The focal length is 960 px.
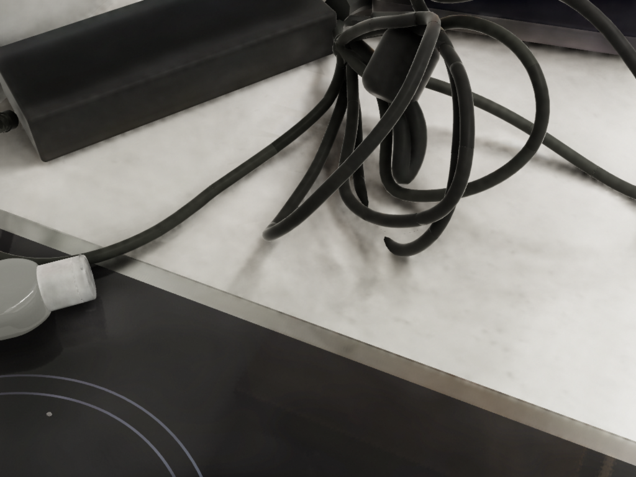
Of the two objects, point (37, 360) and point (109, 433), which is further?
point (37, 360)

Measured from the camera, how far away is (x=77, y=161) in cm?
47.3

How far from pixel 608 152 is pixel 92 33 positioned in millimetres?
267

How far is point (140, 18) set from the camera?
50.7cm

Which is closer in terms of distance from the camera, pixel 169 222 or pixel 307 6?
pixel 169 222

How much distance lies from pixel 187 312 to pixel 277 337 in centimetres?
4.1

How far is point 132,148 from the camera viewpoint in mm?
478

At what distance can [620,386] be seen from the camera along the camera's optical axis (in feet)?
1.195

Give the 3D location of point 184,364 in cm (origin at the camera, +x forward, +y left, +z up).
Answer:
(37.7, 5.2, -5.0)

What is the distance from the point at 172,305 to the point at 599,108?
0.234 meters

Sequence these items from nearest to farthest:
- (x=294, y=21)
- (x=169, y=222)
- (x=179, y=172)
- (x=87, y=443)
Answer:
(x=87, y=443) → (x=169, y=222) → (x=179, y=172) → (x=294, y=21)

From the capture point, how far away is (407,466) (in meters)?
0.340

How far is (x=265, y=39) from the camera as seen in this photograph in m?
0.491

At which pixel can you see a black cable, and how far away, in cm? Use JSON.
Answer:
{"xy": [535, 134], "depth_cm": 39.3}

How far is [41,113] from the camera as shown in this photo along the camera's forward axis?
0.455m

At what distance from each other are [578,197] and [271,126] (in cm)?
15.4

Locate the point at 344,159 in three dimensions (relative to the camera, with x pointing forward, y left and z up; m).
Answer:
(0.441, -0.012, 0.036)

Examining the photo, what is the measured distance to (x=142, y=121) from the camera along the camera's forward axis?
0.485m
